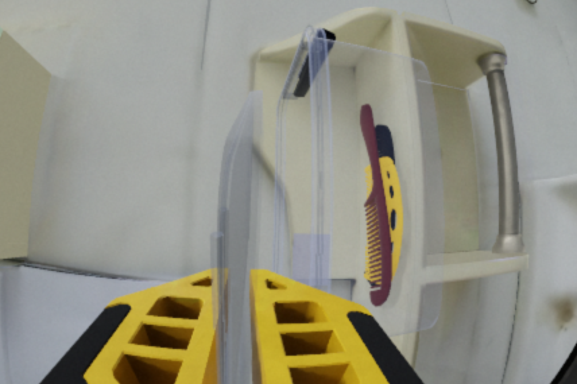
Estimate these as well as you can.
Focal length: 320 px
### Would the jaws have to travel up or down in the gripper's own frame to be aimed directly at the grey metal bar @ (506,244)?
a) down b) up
a)

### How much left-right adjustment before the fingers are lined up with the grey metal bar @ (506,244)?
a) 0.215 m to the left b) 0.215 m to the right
b)

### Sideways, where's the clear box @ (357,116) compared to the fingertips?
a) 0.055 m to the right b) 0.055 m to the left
a)

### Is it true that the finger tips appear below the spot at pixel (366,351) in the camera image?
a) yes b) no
b)

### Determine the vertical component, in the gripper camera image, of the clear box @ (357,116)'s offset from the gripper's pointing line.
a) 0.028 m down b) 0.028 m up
b)

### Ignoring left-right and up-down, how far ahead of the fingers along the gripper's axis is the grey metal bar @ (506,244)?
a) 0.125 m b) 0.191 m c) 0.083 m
c)

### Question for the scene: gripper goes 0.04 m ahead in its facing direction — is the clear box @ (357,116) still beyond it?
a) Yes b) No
a)

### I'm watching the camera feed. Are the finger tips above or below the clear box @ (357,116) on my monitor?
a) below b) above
a)

